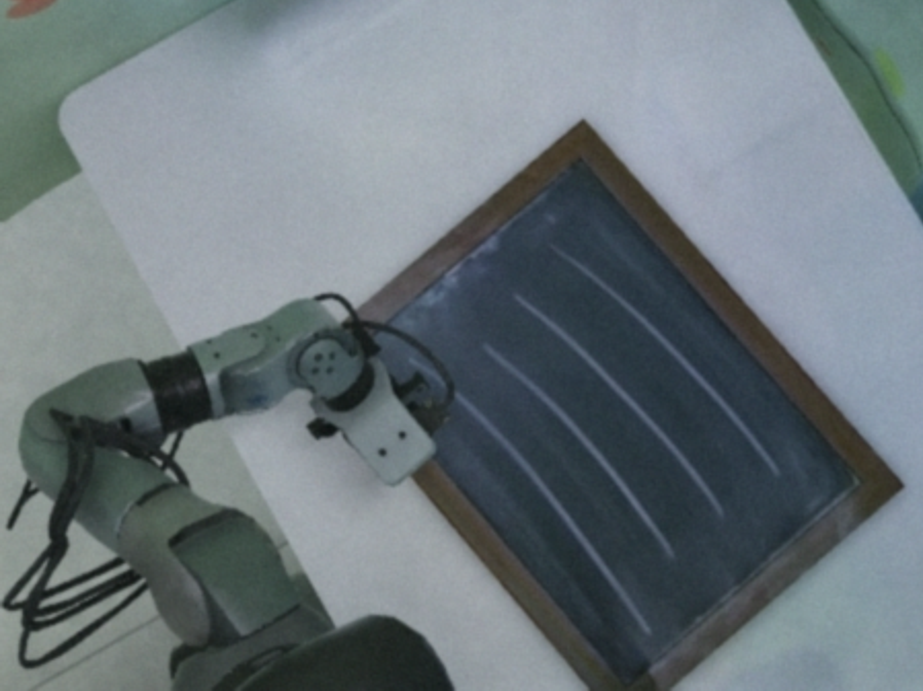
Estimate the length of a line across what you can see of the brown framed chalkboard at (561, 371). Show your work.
Actual span ≈ 39.9 cm
Endpoints: (444, 236), (764, 607)
Span in pixels = √((764 - 444)² + (607 - 236)²) = 490 px
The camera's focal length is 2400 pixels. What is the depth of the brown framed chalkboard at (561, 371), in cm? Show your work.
Depth = focal length · actual span / span in pixels = 2400 · 39.9 / 490 = 195.4 cm
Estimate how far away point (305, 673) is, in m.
1.42
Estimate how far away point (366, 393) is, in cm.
185.7
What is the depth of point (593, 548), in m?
1.95
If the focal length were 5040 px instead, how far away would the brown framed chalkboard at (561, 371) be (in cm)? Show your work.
Depth = focal length · actual span / span in pixels = 5040 · 39.9 / 490 = 410.4 cm
